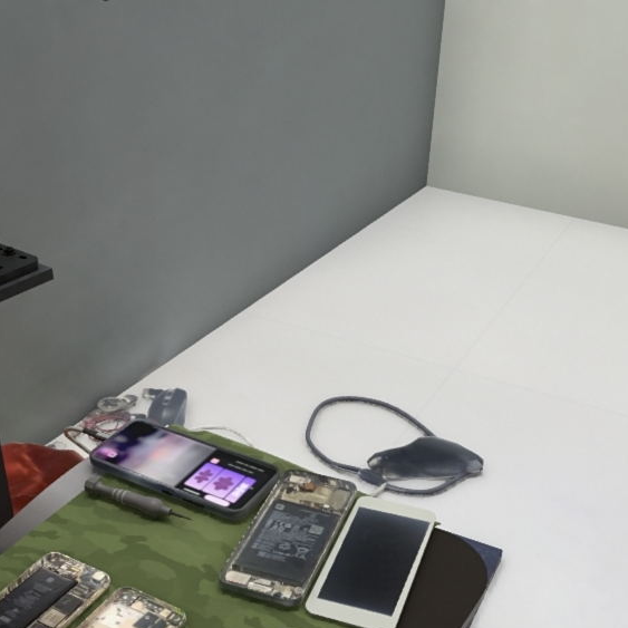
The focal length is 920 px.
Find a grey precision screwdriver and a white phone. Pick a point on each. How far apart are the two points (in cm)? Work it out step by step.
Grey precision screwdriver: at (124, 495), depth ~ 82.1 cm
White phone: at (379, 527), depth ~ 81.1 cm
Gap across the image ~ 22.8 cm
Depth gap = 82.1 - 81.1 = 1.0 cm
Distance = sqrt(gap across the image**2 + depth gap**2) = sqrt(22.8**2 + 1.0**2) = 22.8 cm
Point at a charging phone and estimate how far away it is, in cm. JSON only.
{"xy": [241, 488], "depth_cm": 83.8}
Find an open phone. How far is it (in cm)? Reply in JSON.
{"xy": [25, 600], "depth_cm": 71.9}
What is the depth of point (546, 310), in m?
1.905
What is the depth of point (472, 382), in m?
1.654
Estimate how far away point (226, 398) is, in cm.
157.8
